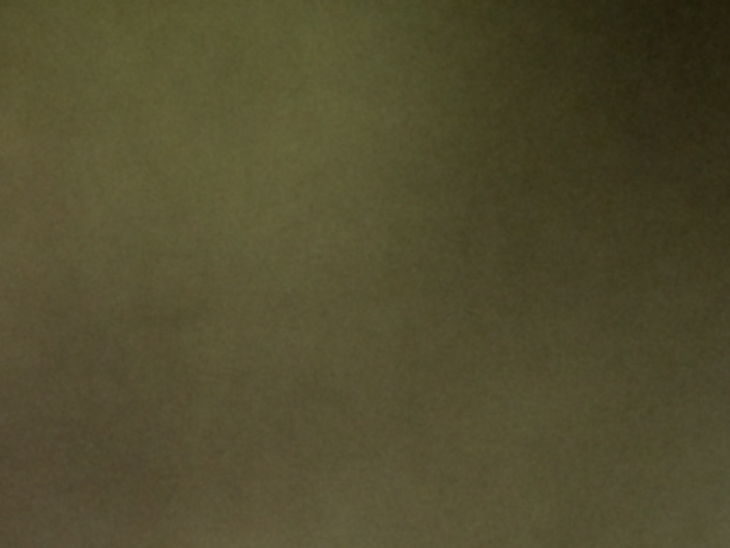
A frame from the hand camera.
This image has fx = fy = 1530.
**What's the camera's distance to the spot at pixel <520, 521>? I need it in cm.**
Roughly 6.6 centimeters.

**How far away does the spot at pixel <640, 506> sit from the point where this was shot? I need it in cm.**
About 6.8 centimeters from the camera.

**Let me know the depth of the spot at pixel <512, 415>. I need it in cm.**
I'd estimate 6.2 centimeters.

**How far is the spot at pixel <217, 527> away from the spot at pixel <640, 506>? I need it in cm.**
About 1.9 centimeters apart.

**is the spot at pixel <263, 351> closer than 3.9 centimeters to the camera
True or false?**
false

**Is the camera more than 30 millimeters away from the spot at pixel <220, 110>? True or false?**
true

